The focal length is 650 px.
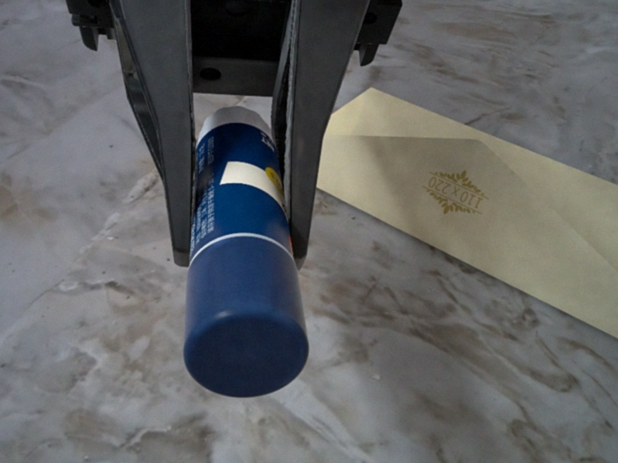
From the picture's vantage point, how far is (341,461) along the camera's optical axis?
244mm

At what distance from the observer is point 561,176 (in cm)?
37.5

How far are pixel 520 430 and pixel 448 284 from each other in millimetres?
81

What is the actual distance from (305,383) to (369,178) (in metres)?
0.13

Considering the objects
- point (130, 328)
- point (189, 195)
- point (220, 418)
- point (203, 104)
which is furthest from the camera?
point (203, 104)

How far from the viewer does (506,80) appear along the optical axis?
1.505 feet

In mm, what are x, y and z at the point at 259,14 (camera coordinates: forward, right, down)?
(204, -15, -67)

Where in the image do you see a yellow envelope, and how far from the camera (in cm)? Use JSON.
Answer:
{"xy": [549, 253], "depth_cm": 30.7}

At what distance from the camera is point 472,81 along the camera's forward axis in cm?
45.7

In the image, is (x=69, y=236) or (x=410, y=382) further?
(x=69, y=236)

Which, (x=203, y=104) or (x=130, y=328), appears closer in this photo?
(x=130, y=328)

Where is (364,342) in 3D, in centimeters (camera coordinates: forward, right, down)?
(28.6, 2.5, 4.9)

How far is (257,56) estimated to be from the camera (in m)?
0.21

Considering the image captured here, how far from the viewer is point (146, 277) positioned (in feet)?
1.03

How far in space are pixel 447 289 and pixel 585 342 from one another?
6.5cm

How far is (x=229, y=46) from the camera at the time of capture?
0.21 meters

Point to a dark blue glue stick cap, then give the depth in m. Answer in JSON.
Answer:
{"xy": [235, 314], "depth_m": 0.125}

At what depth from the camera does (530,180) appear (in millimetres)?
371

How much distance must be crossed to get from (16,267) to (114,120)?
0.13 m
